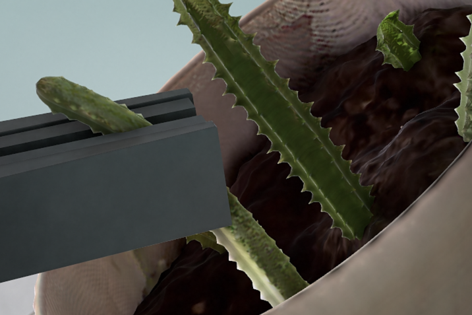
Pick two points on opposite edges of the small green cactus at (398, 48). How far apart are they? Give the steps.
Physical size ≈ 1.5 cm
Endpoints: (387, 15), (406, 71)
Size in the image = √((406 - 387)² + (71 - 15)²) = 59 px
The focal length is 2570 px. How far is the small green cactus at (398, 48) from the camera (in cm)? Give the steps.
Depth = focal length × physical size / size in the image = 2570 × 1.5 / 59 = 65.3 cm
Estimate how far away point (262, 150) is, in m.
0.673
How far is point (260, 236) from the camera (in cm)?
57.0
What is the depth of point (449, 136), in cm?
60.1
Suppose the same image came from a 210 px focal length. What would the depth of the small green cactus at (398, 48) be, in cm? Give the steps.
Depth = focal length × physical size / size in the image = 210 × 1.5 / 59 = 5.3 cm
